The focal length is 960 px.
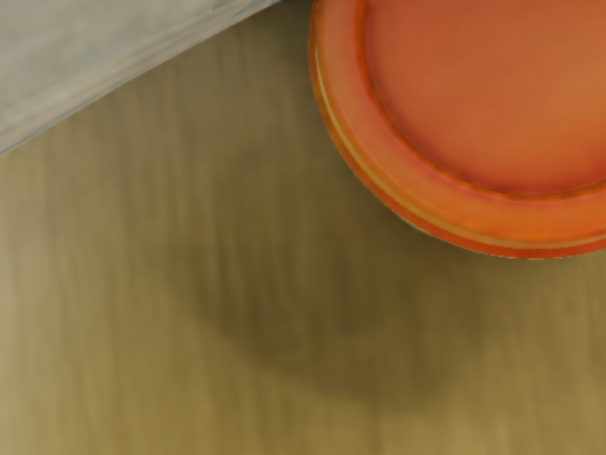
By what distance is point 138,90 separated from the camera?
17.4 cm

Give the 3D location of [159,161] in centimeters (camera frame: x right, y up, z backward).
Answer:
(-2.6, 1.2, -17.3)

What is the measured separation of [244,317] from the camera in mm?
168

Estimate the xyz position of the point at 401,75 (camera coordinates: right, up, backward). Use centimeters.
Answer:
(1.2, 1.8, -11.8)

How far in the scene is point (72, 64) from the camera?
7.2cm

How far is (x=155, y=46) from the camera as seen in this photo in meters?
0.081

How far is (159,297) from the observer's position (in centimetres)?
17.0

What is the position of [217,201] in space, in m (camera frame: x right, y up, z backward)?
(-0.015, 0.005, -0.171)

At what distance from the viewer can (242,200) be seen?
17.1cm

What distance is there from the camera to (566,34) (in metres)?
0.117

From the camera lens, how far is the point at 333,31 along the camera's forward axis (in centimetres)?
11.5

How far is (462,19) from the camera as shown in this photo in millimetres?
118
